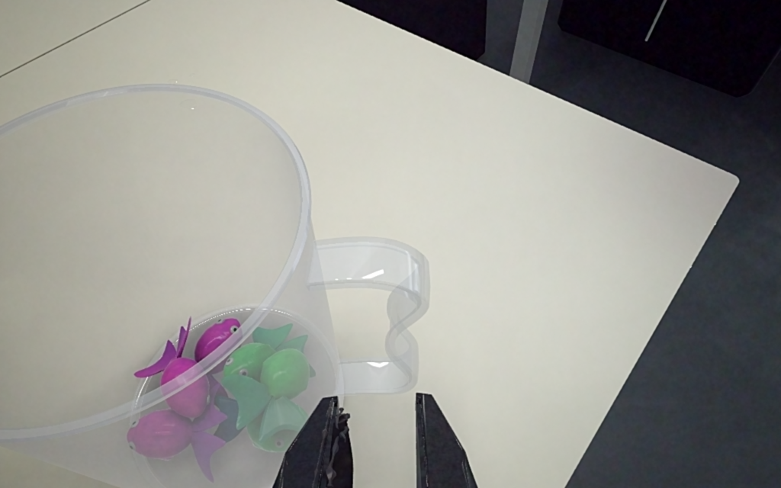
Q: How far are you from the point at <578, 245>? Measure from the fingertips. (Unit: centimeters) No need to be exact. Digits only.
A: 16
Q: Is the fingertip distance to the point at <393, 203> shorter than 29 cm?
A: yes
Q: How big is the sideways gap from the hand to the point at <170, 51>, and which way in centimeters? No need to be exact.
A: left: 15
Q: Tool tip moves 20 cm along its heading. Still short of the point at <170, 51> afterwards?
A: yes
